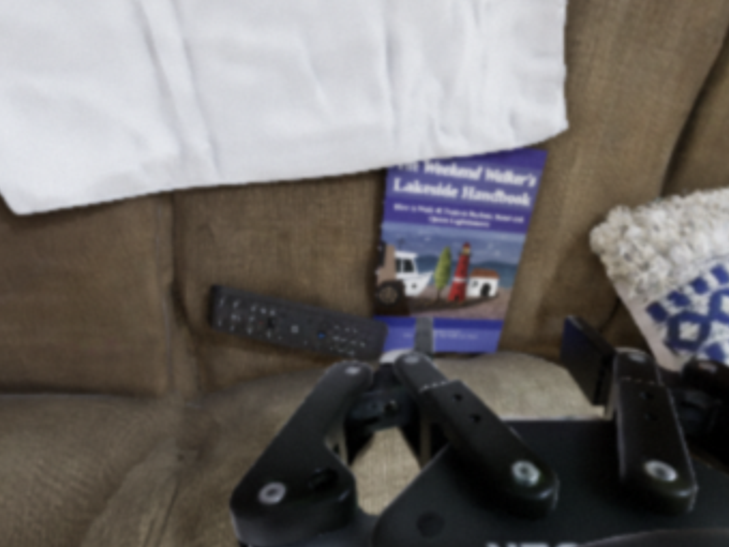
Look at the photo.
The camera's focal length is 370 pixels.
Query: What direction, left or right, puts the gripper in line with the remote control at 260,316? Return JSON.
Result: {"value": "left"}
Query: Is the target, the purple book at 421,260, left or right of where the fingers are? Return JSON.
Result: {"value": "left"}
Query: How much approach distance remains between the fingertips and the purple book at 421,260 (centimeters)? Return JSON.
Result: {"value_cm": 22.6}
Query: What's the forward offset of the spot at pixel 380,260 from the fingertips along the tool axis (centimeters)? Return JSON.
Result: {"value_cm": 21.7}
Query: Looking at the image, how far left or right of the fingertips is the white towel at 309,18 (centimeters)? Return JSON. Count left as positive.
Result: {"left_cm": 12.3}
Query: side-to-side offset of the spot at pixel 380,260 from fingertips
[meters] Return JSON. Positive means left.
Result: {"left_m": 0.077}
